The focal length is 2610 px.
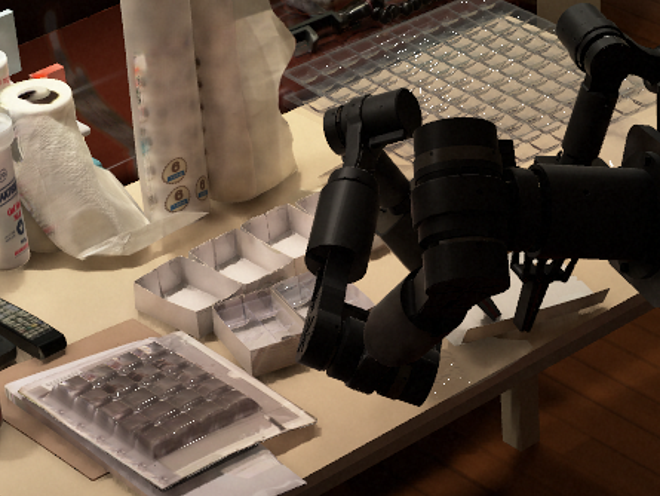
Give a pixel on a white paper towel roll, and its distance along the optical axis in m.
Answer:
(48, 189), 3.447 m

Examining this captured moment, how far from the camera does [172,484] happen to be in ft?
9.804

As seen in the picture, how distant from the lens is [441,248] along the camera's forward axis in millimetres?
2525

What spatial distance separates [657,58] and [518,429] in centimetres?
130.8

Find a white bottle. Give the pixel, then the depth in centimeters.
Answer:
[0,205], 343.2 centimeters

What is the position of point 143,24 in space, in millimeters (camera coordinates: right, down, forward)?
(-243, -290, 3396)

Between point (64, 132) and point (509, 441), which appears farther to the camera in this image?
point (509, 441)

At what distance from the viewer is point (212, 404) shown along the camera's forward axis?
10.160 feet

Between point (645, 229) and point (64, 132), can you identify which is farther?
point (64, 132)

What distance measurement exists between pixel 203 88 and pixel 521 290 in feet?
1.886

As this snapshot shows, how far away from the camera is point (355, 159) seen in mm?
2986

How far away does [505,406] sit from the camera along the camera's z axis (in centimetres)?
429.8

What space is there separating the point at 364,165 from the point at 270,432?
13.45 inches

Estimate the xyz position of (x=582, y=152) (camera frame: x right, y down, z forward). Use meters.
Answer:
(0.298, -0.113, 3.076)

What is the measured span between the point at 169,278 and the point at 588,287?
0.543m

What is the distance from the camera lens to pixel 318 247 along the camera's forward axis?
114.02 inches

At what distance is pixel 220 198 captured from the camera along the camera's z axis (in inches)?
141.52

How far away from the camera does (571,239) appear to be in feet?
8.434

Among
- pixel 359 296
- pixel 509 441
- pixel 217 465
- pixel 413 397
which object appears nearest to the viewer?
pixel 413 397

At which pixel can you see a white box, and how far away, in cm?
[192,290], 340.1 cm
